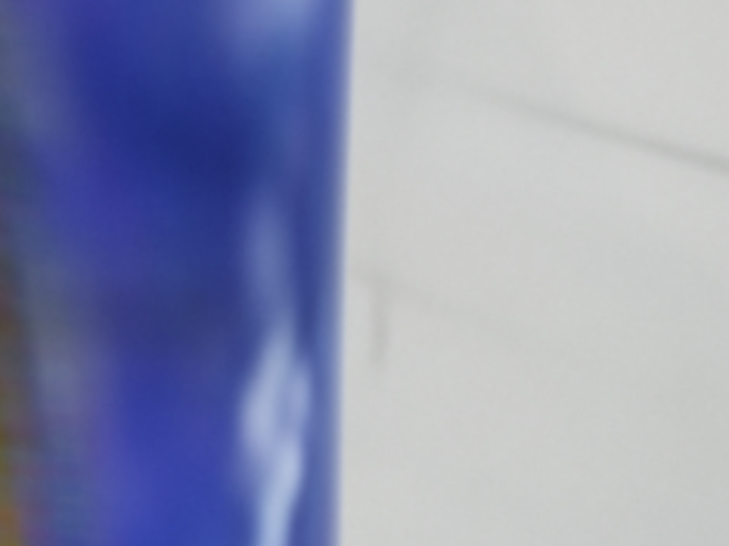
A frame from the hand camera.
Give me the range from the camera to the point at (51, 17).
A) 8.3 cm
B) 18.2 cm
A
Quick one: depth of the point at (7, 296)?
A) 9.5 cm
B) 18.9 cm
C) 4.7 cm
A
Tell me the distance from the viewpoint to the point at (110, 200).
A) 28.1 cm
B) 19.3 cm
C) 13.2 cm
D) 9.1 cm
D
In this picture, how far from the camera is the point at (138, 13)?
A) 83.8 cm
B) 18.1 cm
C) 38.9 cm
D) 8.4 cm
D
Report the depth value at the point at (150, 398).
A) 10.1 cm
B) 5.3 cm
A
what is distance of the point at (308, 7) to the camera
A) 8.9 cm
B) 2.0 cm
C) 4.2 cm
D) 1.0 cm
A
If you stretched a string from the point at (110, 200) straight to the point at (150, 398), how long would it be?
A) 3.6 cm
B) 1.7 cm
B
